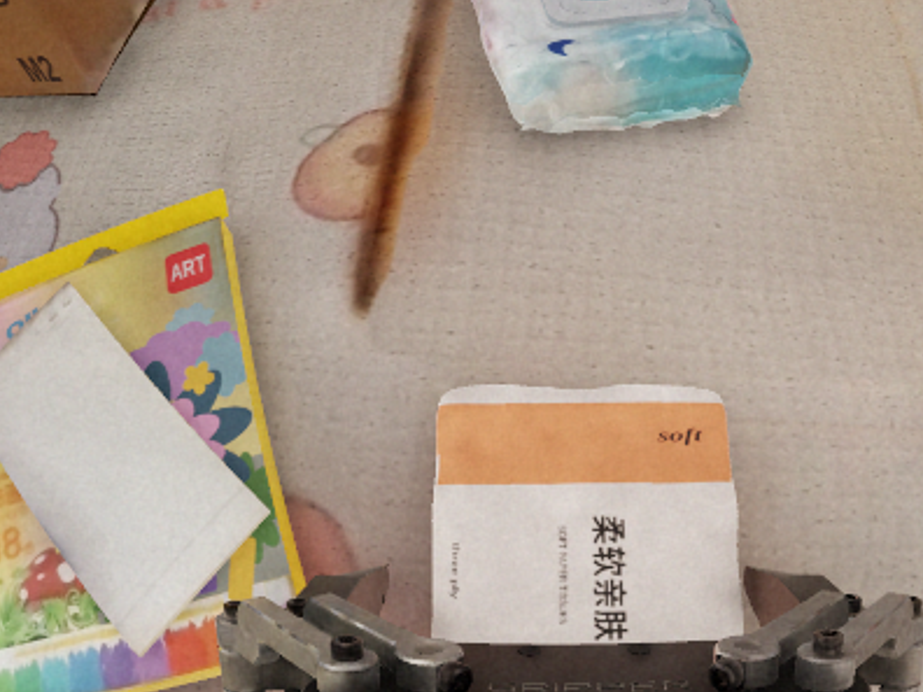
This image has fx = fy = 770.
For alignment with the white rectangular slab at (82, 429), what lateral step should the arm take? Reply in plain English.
Should be 0.172 m to the left.
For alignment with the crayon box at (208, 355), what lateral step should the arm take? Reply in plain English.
Should be 0.127 m to the left.
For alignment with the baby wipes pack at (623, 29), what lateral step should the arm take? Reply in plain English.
Should be 0.027 m to the right.
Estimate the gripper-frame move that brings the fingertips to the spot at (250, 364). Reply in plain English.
It's 0.114 m to the left, 0.060 m up and 0.042 m forward in the gripper's frame.
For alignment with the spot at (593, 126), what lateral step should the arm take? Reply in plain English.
Should be 0.015 m to the right.
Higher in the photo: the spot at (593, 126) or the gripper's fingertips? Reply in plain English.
The spot at (593, 126) is higher in the photo.
